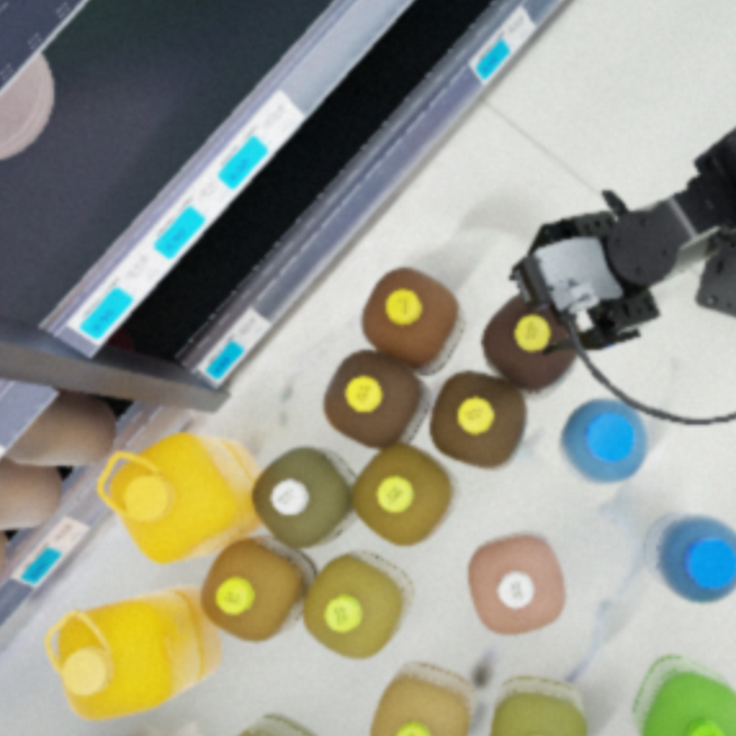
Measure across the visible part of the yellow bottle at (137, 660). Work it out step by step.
Actual span ≈ 9.9 cm
Edges: (122, 599), (149, 709)
Span in pixels = sqrt((149 - 122)^2 + (709 - 599)^2) = 113 px
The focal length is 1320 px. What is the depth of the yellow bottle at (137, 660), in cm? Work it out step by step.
Depth = focal length * actual span / span in pixels = 1320 * 9.9 / 113 = 115.6 cm
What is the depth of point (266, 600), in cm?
123.5
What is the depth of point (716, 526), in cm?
117.6
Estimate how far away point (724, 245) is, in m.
0.997
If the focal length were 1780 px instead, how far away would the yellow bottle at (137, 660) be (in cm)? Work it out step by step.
Depth = focal length * actual span / span in pixels = 1780 * 9.9 / 113 = 155.9 cm
